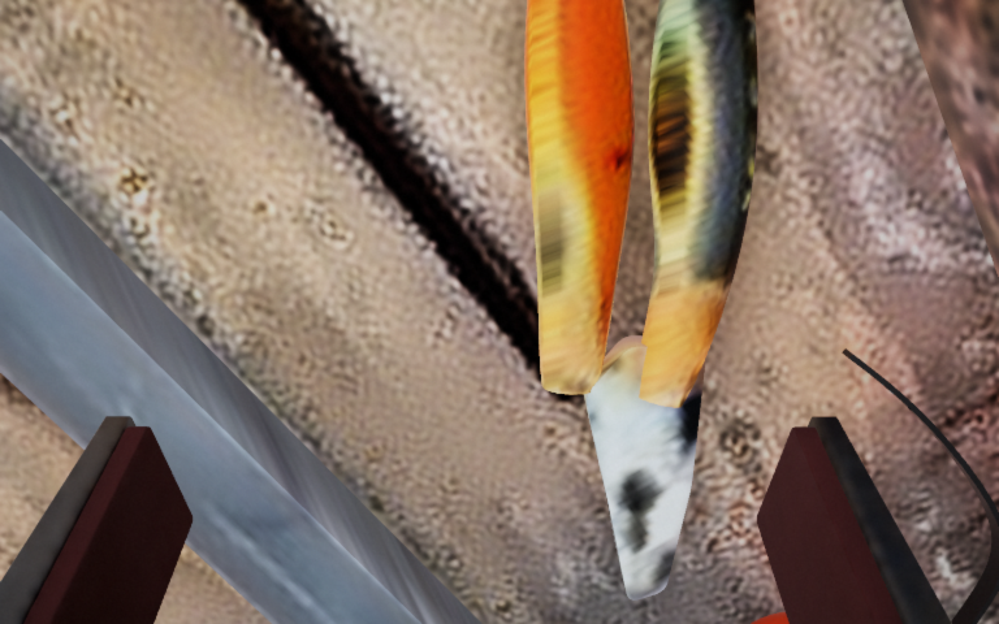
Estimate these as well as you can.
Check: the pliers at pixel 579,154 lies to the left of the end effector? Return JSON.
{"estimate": false}
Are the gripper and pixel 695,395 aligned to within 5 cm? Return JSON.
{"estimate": false}
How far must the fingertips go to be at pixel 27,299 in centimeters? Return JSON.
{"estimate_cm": 14.3}
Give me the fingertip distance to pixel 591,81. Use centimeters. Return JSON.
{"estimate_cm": 10.8}
